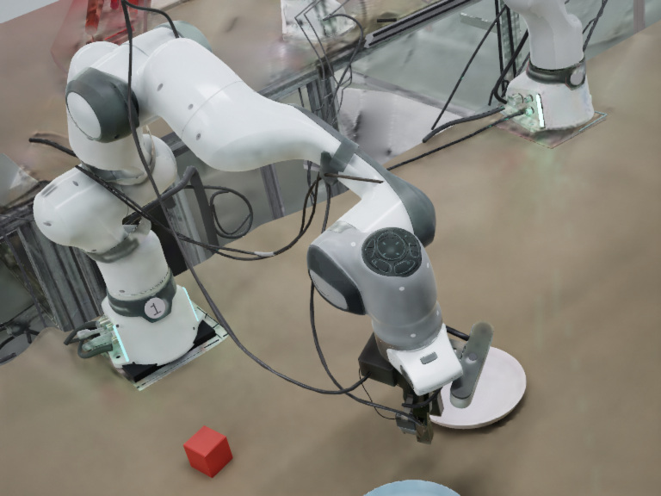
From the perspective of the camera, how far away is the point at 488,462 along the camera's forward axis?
1.520 m

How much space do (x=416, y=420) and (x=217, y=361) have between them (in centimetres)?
60.0

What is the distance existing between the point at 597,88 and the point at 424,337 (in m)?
1.330

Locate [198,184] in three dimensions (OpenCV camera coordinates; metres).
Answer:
(-0.262, -0.125, 2.046)

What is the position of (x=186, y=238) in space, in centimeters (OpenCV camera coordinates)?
(-22.6, -1.4, 161.7)

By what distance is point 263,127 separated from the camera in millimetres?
1289

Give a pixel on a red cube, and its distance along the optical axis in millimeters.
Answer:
[212, 443], 1588 millimeters

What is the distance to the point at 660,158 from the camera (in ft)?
6.890

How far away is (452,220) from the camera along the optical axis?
2055 millimetres

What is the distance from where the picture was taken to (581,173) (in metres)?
2.108

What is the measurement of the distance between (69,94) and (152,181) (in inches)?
6.52

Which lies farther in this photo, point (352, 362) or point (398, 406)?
point (352, 362)

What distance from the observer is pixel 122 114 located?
1.340 meters

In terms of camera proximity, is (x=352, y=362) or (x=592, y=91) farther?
(x=592, y=91)

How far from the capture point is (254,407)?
1712mm

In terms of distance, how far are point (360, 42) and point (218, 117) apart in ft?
5.059

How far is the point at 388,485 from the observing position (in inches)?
55.81

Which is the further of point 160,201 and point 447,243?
point 447,243
